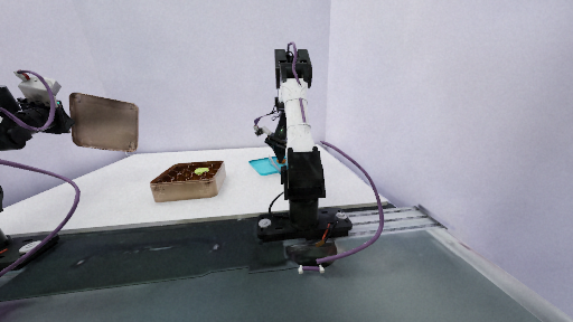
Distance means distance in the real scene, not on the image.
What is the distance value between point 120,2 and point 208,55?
425 millimetres

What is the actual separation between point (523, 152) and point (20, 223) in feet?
3.487

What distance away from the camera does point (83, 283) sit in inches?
11.31

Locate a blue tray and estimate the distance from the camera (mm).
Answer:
(261, 169), 746 mm

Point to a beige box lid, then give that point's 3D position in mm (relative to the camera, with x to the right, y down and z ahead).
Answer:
[109,129], at (-647, -116, 649)

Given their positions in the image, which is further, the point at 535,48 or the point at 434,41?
the point at 434,41

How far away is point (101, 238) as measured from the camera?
15.10 inches

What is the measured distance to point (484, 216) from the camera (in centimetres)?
32.6

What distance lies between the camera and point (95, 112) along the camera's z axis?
2.044 ft

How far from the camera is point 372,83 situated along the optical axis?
24.83 inches

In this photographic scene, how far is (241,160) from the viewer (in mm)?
882

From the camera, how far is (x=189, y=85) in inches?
38.56

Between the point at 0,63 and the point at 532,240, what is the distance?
1.403 metres

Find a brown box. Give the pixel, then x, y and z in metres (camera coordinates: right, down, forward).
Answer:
[167, 191], at (-0.345, 0.089, 0.514)

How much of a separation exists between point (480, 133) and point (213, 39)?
111.2 cm

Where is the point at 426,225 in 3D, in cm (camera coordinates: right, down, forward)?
(32.3, 14.8, 40.9)

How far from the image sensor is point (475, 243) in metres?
0.344

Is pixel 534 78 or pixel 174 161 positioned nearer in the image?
pixel 534 78

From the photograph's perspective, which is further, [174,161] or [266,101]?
[266,101]

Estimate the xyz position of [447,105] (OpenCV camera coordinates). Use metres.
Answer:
(0.342, -0.118, 0.379)
